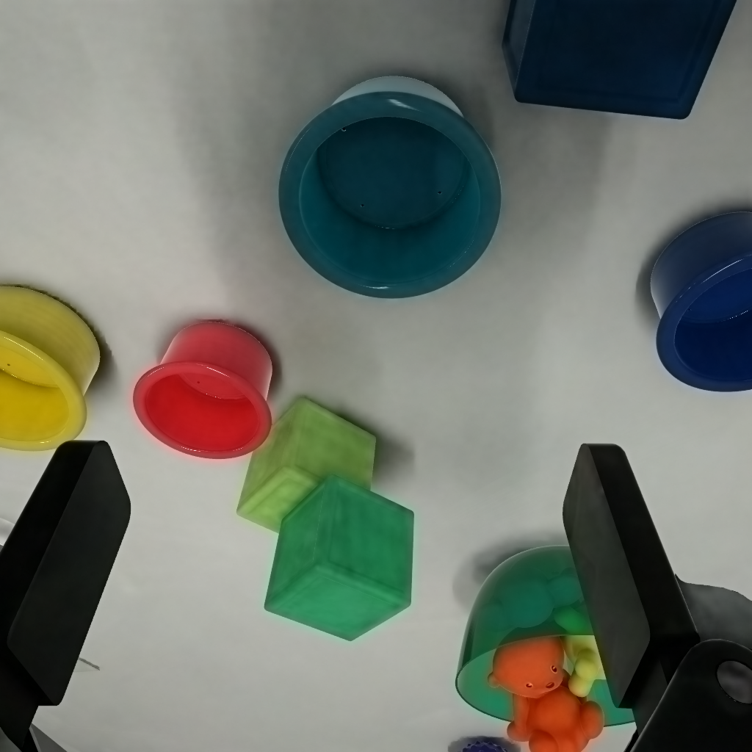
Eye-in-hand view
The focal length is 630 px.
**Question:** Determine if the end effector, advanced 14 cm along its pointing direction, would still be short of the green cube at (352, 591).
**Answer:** no

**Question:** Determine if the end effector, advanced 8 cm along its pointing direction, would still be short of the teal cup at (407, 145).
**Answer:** yes

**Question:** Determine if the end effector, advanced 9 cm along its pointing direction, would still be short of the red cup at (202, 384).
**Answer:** yes

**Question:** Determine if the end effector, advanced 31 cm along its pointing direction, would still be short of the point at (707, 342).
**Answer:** no

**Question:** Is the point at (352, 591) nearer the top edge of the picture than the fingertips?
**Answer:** no

